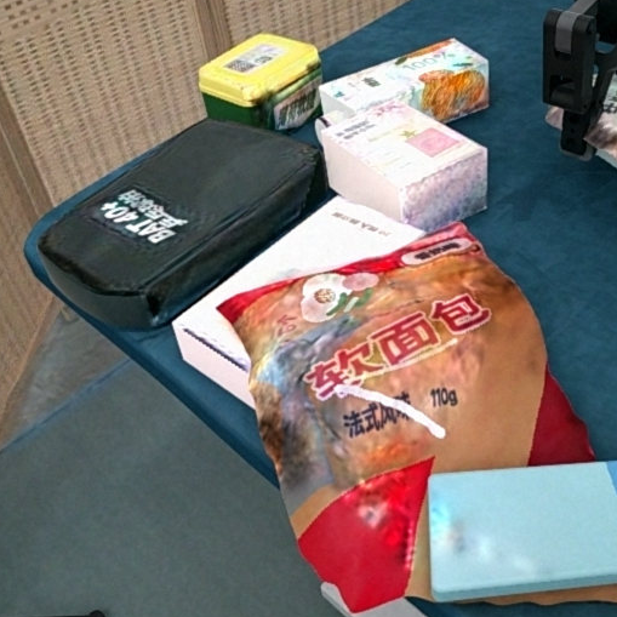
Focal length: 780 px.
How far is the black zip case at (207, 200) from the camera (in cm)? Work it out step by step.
Real size ~ 20.8 cm
Edges: (69, 300), (296, 138)
Size in the image = sqrt((296 - 69)**2 + (300 - 138)**2) = 279 px
Distance from the camera = focal length * real size / size in the image = 780 * 20.8 / 279 = 58.2 cm
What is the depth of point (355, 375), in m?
0.39
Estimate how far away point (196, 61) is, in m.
1.63
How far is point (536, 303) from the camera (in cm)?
48.0
